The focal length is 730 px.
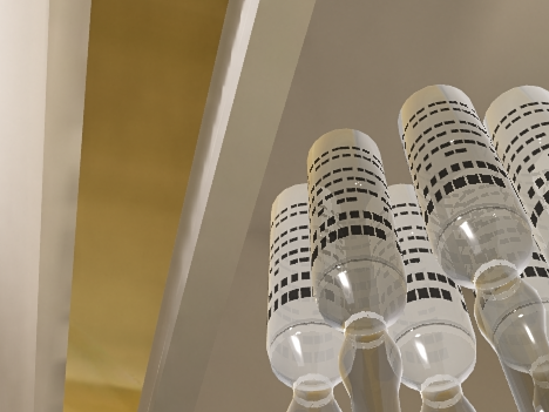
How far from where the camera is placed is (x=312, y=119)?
0.173m

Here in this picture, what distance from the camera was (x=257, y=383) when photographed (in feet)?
0.477

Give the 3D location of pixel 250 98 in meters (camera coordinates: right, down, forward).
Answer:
(-0.001, -0.006, 0.043)

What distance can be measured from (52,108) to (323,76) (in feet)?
0.434

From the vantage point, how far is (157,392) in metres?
0.054

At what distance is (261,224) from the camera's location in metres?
0.189

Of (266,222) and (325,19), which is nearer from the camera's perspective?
(325,19)

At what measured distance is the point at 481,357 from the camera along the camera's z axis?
0.173m

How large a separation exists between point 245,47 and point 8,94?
0.020m

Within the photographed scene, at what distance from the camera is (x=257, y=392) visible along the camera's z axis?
143 millimetres

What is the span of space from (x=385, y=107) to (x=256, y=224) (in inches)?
1.78

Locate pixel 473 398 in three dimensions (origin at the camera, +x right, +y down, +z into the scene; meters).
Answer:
(0.044, 0.042, 0.159)

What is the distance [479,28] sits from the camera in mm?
160

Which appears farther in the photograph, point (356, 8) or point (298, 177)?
point (298, 177)

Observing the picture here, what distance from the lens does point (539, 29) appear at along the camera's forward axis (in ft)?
0.526
